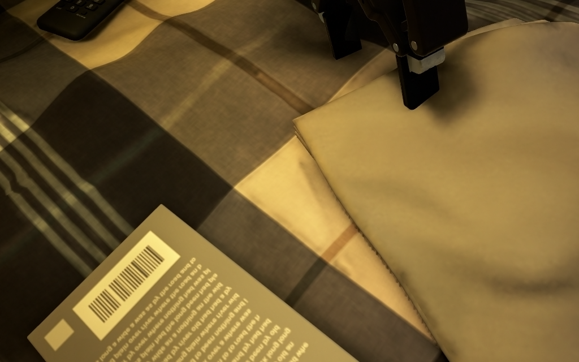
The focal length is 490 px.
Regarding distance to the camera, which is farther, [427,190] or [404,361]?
[427,190]

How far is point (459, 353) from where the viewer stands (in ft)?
0.75

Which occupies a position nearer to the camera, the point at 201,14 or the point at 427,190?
the point at 427,190

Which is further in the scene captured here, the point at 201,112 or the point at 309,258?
the point at 201,112

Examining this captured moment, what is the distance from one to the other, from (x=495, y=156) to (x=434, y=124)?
1.50 inches

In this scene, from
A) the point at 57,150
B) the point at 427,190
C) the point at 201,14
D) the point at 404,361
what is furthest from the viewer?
the point at 201,14

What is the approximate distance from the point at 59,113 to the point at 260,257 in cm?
18.8

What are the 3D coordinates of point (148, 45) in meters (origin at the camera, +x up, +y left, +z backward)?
(0.105, 0.108, -0.378)

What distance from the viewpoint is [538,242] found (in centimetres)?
23.9

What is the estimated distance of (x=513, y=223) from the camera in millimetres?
248

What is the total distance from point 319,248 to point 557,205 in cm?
12.6

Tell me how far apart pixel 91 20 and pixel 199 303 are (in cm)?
27.1

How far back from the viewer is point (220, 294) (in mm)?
253

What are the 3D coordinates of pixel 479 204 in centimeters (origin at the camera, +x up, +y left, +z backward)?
(-1.2, -10.0, -25.9)

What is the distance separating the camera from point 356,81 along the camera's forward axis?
1.121 ft

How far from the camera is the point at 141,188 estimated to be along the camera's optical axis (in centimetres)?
32.3

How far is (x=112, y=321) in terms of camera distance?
25.6 centimetres

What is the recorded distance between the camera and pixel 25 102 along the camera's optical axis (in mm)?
359

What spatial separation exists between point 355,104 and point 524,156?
0.10m

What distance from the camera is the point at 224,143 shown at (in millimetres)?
333

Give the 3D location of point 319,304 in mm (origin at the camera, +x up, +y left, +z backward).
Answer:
(-67, -16, -268)

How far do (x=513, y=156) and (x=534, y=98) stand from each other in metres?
0.04

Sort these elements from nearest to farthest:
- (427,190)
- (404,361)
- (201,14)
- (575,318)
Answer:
(575,318) < (404,361) < (427,190) < (201,14)
